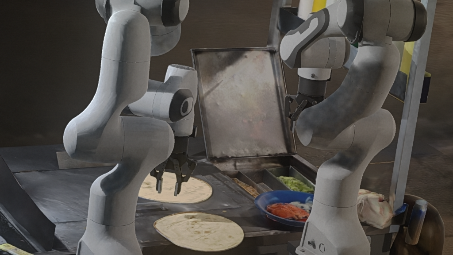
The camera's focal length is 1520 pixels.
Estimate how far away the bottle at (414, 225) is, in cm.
430.7
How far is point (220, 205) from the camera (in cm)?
414.3
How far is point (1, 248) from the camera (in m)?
3.687
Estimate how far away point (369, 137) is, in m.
3.756
